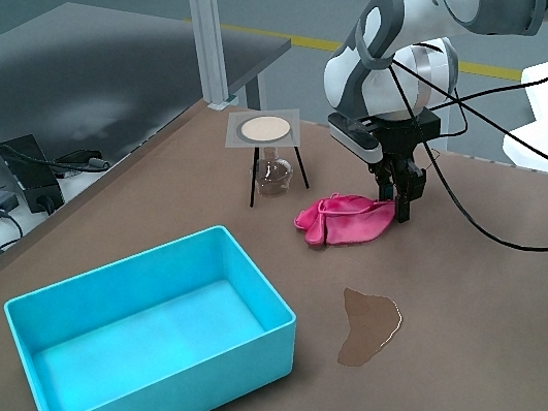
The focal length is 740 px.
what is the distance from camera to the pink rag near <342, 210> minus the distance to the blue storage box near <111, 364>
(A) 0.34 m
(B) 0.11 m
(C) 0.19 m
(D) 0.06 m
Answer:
C
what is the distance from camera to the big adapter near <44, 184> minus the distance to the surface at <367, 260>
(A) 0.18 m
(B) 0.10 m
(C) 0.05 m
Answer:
A
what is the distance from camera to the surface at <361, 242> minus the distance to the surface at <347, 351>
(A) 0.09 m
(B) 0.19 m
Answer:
B
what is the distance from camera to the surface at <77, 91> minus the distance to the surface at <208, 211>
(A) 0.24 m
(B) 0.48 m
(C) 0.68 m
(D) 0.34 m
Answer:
B
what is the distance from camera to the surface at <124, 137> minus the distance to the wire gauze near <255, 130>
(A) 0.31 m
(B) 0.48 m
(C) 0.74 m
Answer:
A
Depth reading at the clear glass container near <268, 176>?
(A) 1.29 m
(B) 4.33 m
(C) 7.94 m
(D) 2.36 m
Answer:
A
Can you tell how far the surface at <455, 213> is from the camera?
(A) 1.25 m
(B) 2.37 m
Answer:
A
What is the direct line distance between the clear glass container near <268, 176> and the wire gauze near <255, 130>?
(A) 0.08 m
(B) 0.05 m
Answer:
A
